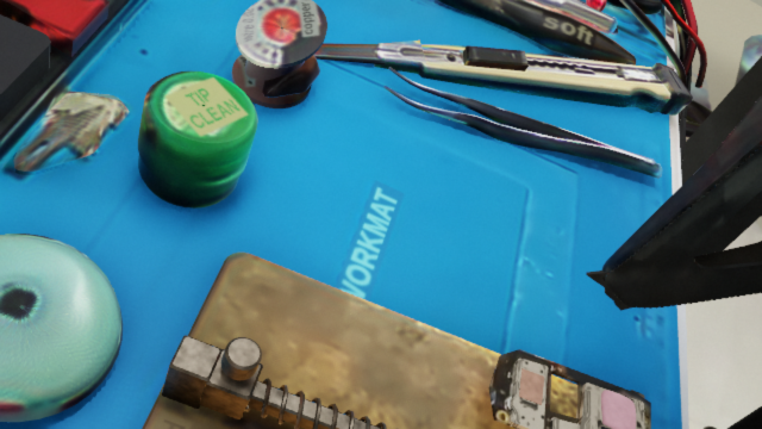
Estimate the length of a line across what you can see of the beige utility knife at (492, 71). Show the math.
Real size ≈ 1.6 cm
Edges: (490, 89), (496, 49)
Size in pixels = √((496 - 490)² + (89 - 49)²) = 40 px
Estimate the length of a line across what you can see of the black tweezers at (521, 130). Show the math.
Real size ≈ 1.2 cm
Edges: (517, 145), (526, 116)
Size in pixels = √((526 - 517)² + (145 - 116)²) = 30 px
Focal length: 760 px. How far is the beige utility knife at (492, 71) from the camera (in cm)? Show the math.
Distance from the camera = focal length · real size / size in pixels = 760 · 1.6 / 40 = 30.4 cm
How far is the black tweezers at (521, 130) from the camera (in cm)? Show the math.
Distance from the camera = focal length · real size / size in pixels = 760 · 1.2 / 30 = 30.4 cm
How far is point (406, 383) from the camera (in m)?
0.193
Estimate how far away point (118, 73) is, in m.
0.234
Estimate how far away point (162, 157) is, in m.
0.196
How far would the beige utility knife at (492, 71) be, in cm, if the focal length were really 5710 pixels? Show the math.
Distance from the camera = focal length · real size / size in pixels = 5710 · 1.6 / 40 = 228.4 cm
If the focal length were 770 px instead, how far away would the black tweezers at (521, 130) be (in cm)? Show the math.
Distance from the camera = focal length · real size / size in pixels = 770 · 1.2 / 30 = 30.8 cm
